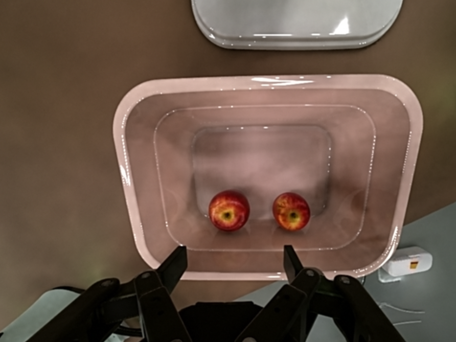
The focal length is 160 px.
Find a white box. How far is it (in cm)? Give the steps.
Position in the image: (408, 259)
Opposite edges: (404, 248), (409, 273)
Size in the image = sqrt((409 - 404)^2 + (273 - 248)^2) = 25 px
Physical size ≈ 16.7 cm
Depth = focal length * physical size / size in the image = 160 * 16.7 / 25 = 106.9 cm
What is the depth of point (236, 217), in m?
0.28
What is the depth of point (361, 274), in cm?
21.1
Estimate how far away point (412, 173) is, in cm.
18.0
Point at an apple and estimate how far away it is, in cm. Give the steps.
Position in the image: (225, 214)
Opposite edges: (229, 189), (229, 232)
Size in the image = 232 - 189 = 43 px
Physical size ≈ 7.6 cm
Depth = focal length * physical size / size in the image = 160 * 7.6 / 43 = 28.3 cm
